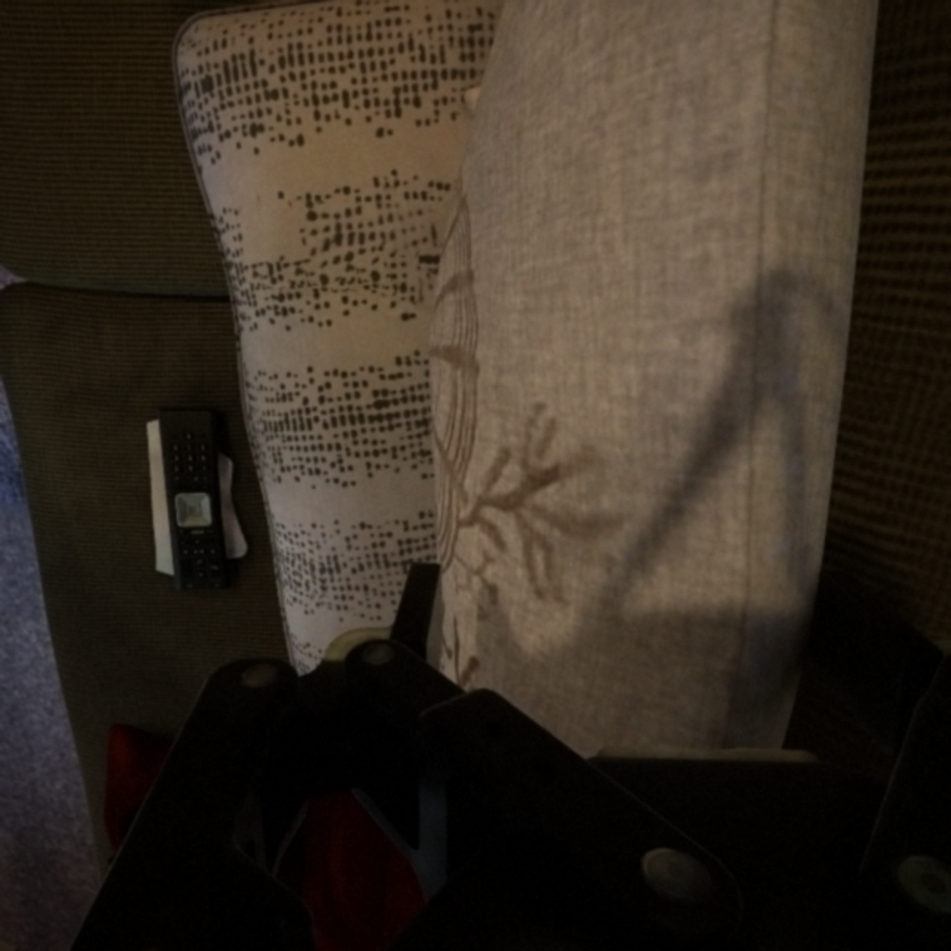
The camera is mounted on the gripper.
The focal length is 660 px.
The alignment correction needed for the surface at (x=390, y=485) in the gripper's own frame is 0.110 metres left and 0.085 metres down.
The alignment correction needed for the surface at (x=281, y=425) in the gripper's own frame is 0.192 metres left and 0.042 metres down.
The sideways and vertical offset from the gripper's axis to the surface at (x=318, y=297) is 0.155 metres left and 0.052 metres up.
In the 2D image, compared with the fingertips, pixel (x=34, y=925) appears lower.
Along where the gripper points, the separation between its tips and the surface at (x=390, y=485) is 0.323 metres.
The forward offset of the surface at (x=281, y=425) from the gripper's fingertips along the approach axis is 0.334 metres.
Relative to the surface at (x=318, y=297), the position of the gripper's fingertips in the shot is lower.
